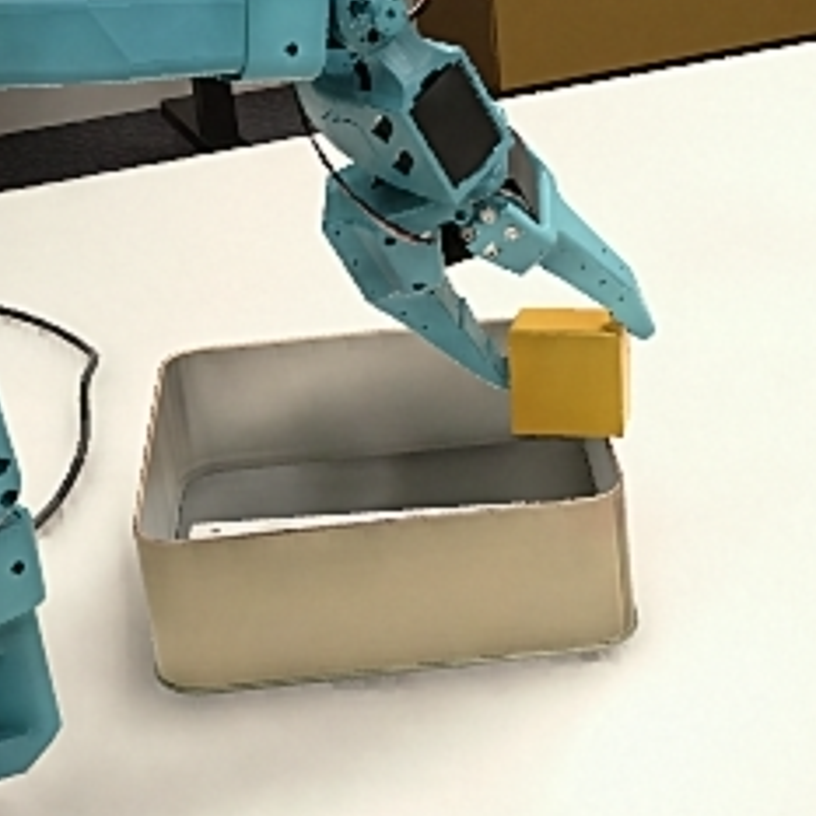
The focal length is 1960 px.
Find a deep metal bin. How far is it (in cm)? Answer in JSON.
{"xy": [236, 460], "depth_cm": 83.0}
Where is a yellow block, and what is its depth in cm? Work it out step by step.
Pixel: (576, 369)
Opposite edges: (569, 309), (569, 434)
Size in pixels = 434 - 309 = 125 px
Physical size ≈ 4.4 cm
Depth = focal length * physical size / size in pixels = 1960 * 4.4 / 125 = 69.0 cm
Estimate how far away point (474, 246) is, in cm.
62.5
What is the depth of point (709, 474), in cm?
81.2
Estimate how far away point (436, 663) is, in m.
0.685
